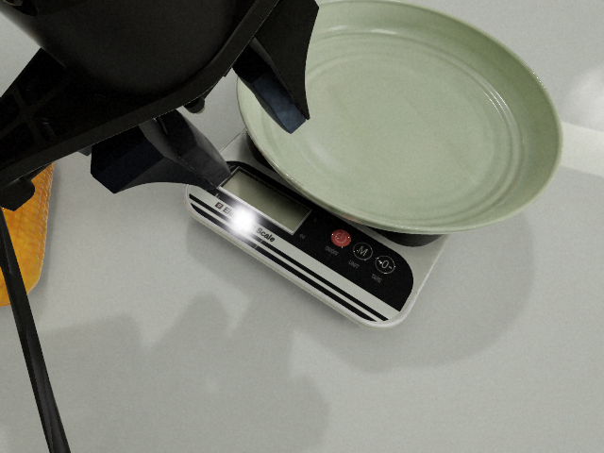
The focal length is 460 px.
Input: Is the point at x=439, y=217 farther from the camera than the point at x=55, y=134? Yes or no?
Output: Yes
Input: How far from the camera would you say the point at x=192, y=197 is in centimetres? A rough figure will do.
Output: 26
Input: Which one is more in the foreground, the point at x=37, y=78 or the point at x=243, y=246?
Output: point at x=37, y=78
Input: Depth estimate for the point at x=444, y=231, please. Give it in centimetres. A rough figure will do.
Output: 22
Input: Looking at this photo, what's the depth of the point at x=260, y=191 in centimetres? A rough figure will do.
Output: 28
